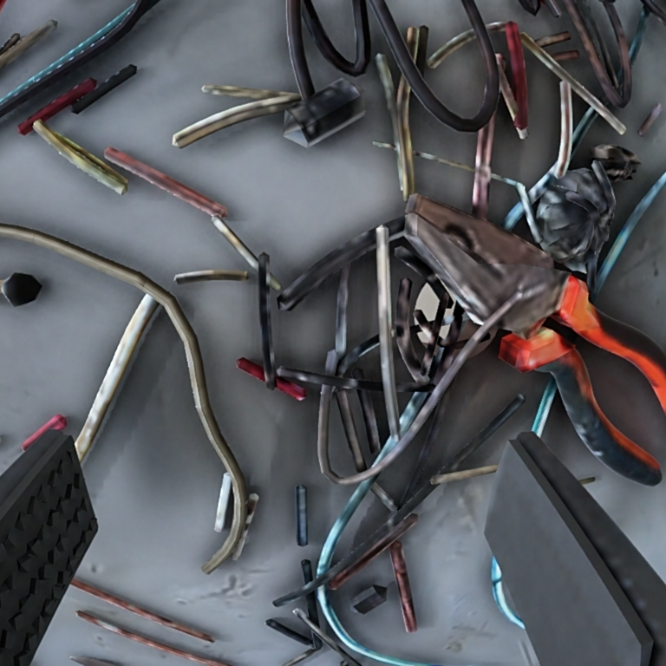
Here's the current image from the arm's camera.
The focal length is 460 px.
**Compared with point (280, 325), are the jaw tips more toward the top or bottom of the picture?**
The jaw tips are nearer the bottom of the picture than point (280, 325).

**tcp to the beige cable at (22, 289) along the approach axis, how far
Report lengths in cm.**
6.8 cm in the pointing direction.

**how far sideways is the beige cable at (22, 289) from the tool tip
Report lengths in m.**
About 0.097 m left, I think.

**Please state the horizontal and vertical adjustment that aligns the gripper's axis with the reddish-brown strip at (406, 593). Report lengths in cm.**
Go 5.0 cm right and 11.9 cm down.

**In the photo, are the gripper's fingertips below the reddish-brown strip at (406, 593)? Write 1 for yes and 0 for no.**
0.

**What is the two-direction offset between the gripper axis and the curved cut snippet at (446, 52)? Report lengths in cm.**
Move the gripper 5.5 cm right and 10.9 cm up.

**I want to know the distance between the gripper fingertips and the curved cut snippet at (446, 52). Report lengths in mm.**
156 mm away.

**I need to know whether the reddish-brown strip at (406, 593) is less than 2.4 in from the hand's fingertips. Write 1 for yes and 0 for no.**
0

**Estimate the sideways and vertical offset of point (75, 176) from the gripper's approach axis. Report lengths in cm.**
The in-plane displacement from the gripper axis to point (75, 176) amounts to 8.0 cm left and 6.4 cm up.

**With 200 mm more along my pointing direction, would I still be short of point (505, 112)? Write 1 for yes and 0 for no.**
0

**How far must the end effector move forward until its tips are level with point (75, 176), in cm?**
8.5 cm.

